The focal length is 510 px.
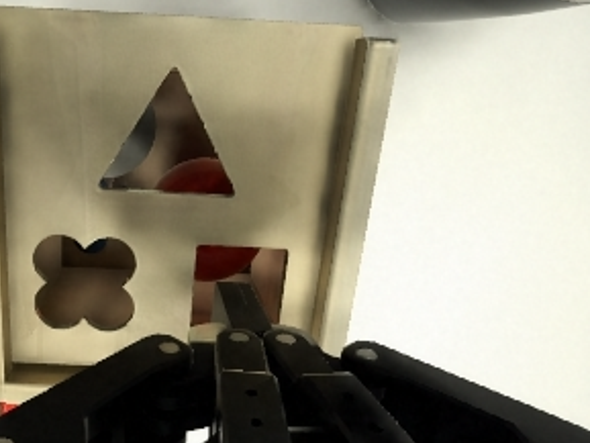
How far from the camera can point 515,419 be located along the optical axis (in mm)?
114

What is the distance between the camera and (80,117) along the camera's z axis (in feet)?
0.536

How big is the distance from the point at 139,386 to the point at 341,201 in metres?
0.104

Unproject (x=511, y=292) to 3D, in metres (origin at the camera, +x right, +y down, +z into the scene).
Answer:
(0.135, 0.049, 0.389)

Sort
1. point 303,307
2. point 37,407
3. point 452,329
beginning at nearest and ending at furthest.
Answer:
point 37,407 → point 303,307 → point 452,329

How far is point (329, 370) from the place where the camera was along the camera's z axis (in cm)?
11.9

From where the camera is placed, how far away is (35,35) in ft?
0.502

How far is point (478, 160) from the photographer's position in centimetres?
35.6

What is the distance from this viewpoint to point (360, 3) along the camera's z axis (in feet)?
1.020

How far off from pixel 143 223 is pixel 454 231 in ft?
0.786

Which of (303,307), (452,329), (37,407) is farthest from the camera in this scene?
(452,329)

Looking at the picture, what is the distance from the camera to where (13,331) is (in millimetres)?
176

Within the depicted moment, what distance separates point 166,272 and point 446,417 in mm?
106

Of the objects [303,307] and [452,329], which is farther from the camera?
[452,329]

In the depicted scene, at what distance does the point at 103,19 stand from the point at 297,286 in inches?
4.68

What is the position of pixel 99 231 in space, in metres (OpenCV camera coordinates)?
(-0.072, 0.004, 0.175)

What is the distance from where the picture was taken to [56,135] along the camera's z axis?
16.3cm

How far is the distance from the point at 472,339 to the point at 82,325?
0.290 m

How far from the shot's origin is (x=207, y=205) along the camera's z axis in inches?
7.23

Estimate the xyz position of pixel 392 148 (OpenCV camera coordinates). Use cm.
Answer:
(5.3, -4.4, 33.9)

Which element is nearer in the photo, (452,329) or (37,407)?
(37,407)

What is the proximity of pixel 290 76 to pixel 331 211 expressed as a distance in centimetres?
4.9
